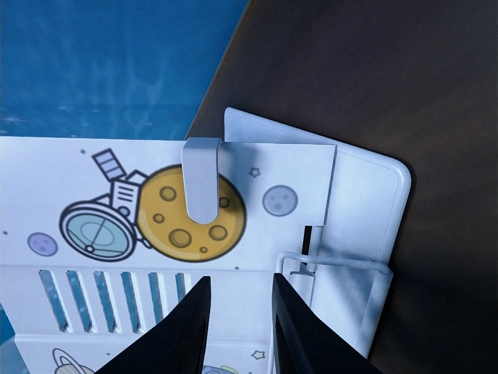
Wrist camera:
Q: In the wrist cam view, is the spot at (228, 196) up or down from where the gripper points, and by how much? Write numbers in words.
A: Twenty-three millimetres up
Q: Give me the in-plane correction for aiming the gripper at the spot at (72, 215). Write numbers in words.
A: Eighty-eight millimetres to the left and twelve millimetres up
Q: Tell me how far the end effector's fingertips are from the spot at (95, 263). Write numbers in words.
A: Ninety-three millimetres
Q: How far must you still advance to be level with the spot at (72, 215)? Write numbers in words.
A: Thirty-seven millimetres
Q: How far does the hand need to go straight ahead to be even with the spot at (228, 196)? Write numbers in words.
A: Thirty-eight millimetres
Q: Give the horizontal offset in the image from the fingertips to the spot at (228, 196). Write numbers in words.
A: Seven millimetres to the left
